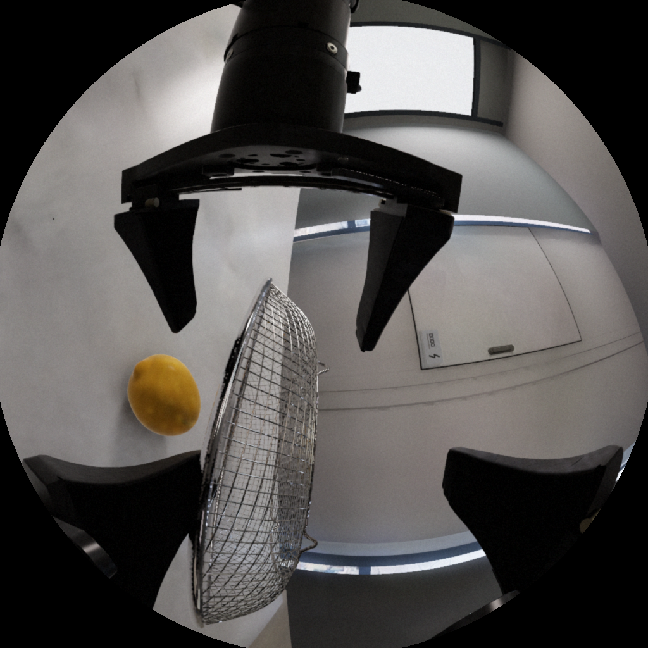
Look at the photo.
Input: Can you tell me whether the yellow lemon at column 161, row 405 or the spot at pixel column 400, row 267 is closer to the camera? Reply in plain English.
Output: Of the yellow lemon at column 161, row 405 and the spot at pixel column 400, row 267, the shallower in depth is the spot at pixel column 400, row 267.
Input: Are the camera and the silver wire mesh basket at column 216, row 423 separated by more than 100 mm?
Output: No
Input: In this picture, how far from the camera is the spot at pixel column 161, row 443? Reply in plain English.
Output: From the lens, the spot at pixel column 161, row 443 is about 149 mm away.
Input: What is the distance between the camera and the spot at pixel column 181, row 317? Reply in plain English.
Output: Relative to the camera, the spot at pixel column 181, row 317 sits at a depth of 109 mm.
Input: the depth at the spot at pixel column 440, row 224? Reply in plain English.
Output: Along the camera's viewing axis, the spot at pixel column 440, row 224 is 69 mm out.
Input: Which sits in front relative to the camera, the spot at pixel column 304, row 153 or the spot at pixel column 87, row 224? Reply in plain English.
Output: In the comparison between the spot at pixel column 304, row 153 and the spot at pixel column 87, row 224, the closer to the camera is the spot at pixel column 304, row 153.
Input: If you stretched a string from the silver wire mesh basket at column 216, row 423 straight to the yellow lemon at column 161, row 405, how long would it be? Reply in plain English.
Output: Straight-line distance, the silver wire mesh basket at column 216, row 423 to the yellow lemon at column 161, row 405: 80 mm.
